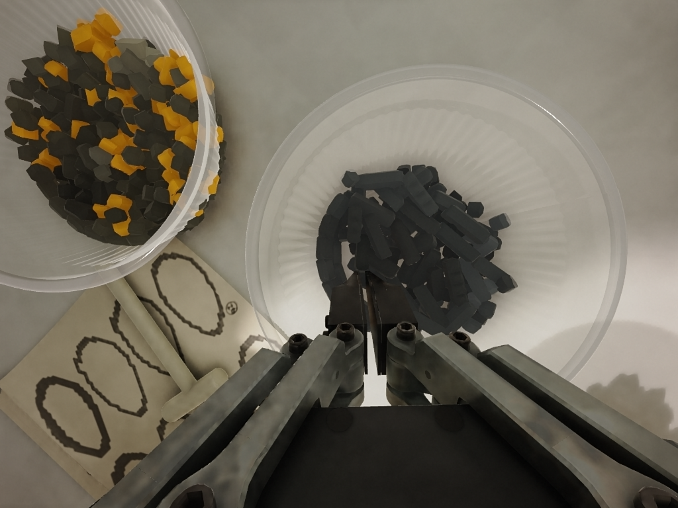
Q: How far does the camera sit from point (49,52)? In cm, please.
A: 12.8
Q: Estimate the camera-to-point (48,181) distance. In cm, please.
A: 13.3
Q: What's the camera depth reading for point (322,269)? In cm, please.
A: 13.9
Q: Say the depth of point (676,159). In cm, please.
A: 14.2
